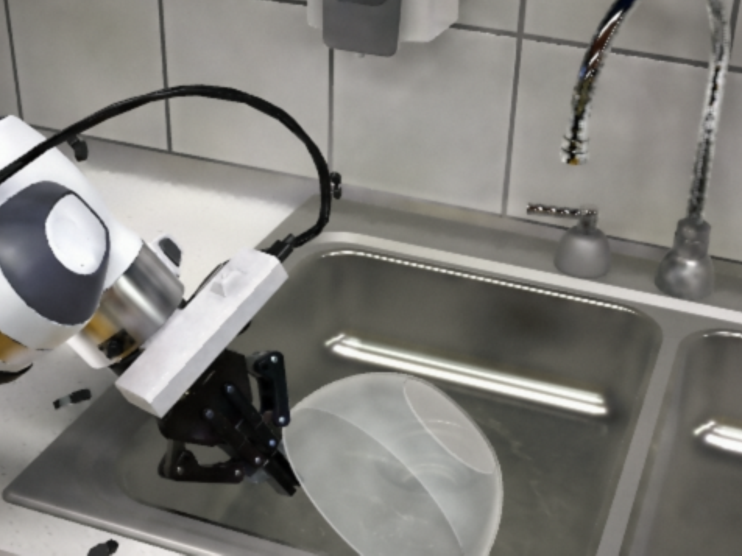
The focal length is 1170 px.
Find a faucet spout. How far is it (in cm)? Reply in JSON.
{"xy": [717, 86], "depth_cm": 103.5}
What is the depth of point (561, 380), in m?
1.166
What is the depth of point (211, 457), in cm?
102.2
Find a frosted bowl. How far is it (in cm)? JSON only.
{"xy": [413, 489], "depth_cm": 85.0}
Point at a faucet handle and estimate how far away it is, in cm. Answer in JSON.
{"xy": [586, 225], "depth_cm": 113.1}
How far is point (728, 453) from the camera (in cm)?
111.2
